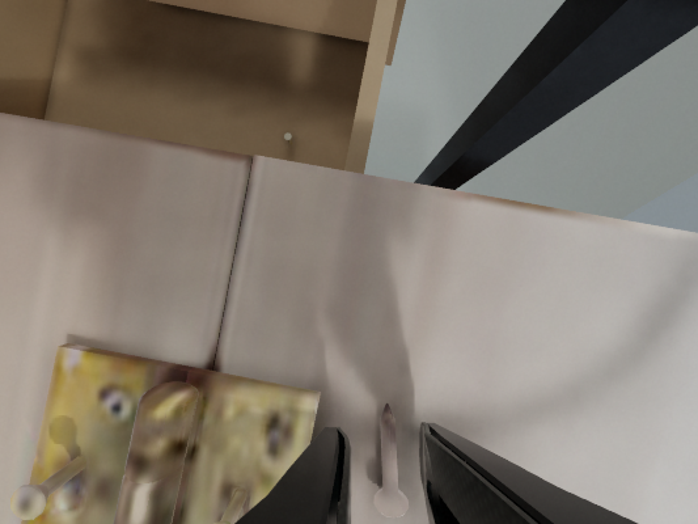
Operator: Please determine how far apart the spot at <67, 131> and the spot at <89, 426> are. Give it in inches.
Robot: 3.4 in
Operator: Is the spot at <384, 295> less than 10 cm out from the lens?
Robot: yes
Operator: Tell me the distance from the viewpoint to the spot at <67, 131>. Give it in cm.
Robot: 7.2 cm
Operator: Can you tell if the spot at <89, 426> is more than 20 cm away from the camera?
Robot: no
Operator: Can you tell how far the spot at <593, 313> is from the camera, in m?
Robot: 0.072 m
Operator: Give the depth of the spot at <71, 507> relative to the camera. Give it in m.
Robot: 0.067 m
